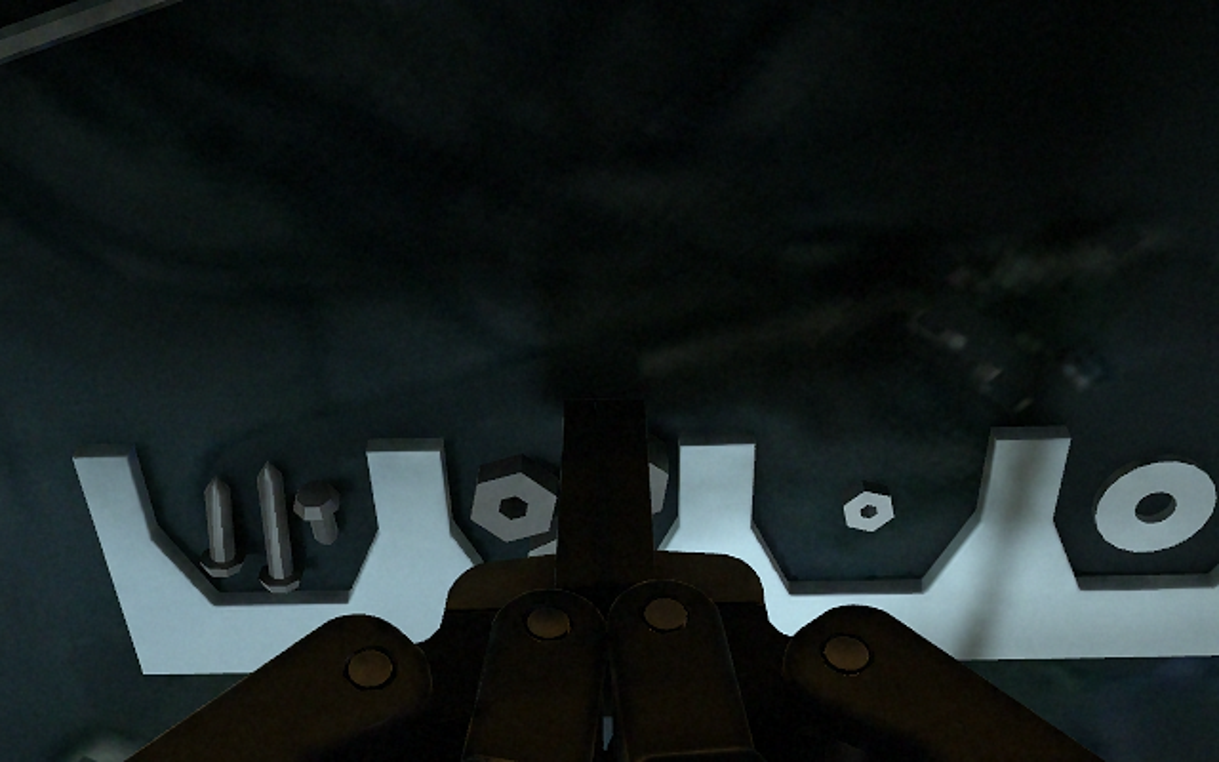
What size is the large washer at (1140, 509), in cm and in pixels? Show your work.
Real span: about 1.9 cm
Endpoints: (1099, 530), (1207, 476)
Apparent span = sqrt((1207 - 1099)^2 + (530 - 476)^2) = 121 px
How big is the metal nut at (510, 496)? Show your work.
Real span: about 1.3 cm
Endpoints: (474, 490), (553, 504)
Apparent span = sqrt((553 - 474)^2 + (504 - 490)^2) = 80 px
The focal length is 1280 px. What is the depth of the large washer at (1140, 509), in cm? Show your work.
Distance from the camera = focal length * real span / apparent span = 1280 * 1.9 / 121 = 20.1 cm
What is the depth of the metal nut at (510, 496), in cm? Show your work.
Distance from the camera = focal length * real span / apparent span = 1280 * 1.3 / 80 = 20.8 cm
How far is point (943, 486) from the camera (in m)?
0.213
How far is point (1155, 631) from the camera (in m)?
0.227
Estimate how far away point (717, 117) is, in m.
0.176
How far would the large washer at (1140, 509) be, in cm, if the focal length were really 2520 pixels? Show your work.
Distance from the camera = focal length * real span / apparent span = 2520 * 1.9 / 121 = 39.6 cm
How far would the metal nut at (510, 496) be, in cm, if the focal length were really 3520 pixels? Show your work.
Distance from the camera = focal length * real span / apparent span = 3520 * 1.3 / 80 = 57.2 cm
